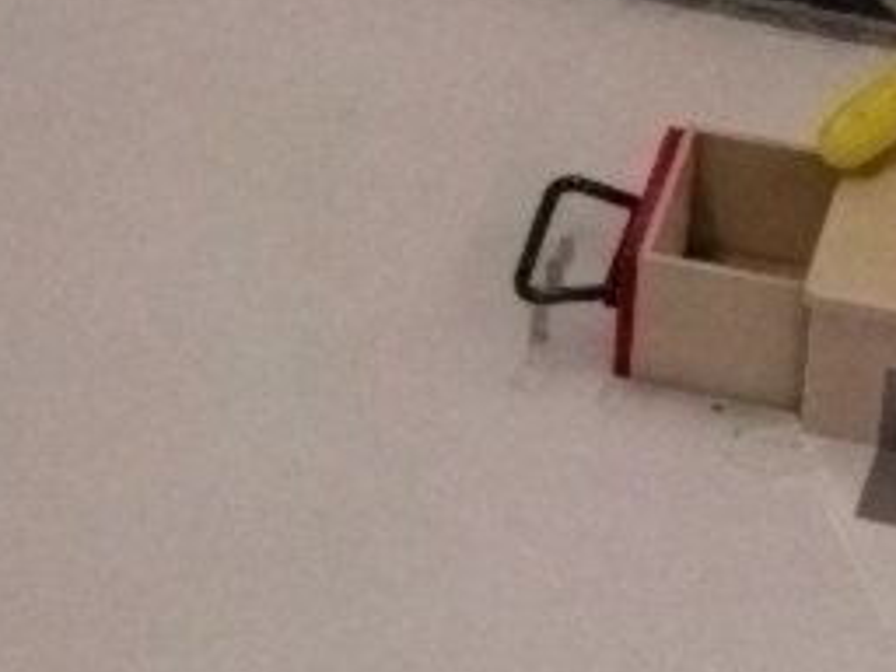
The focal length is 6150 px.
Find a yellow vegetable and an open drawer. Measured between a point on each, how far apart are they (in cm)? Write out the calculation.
Yellow vegetable: pixel (876, 127), depth: about 321.4 cm
Open drawer: pixel (687, 295), depth: about 318.8 cm
Offset in the image plane: about 13.0 cm
Depth offset = 321.4 - 318.8 = 2.6 cm
Total distance = sqrt(offset in the image plane^2 + depth offset^2) = sqrt(13.0^2 + 2.6^2) = 13.3 cm
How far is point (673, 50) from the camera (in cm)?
345.1
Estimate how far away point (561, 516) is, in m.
3.147
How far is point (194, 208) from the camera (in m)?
3.301
